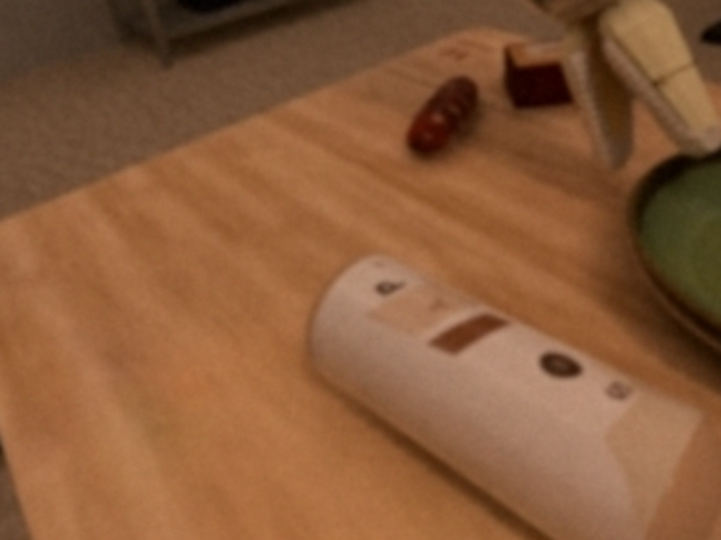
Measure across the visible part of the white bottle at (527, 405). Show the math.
True span ~ 6.4 cm
Edges: (486, 490), (559, 342)
Span in the image = sqrt((559 - 486)**2 + (490 - 342)**2) = 165 px
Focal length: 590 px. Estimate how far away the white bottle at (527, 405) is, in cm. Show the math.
Distance from the camera = focal length * true span / span in the image = 590 * 6.4 / 165 = 22.9 cm
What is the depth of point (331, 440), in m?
0.287
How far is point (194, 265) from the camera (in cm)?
41.0
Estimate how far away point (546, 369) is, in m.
0.226
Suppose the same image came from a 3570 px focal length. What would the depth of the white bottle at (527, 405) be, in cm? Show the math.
Distance from the camera = focal length * true span / span in the image = 3570 * 6.4 / 165 = 138.5 cm
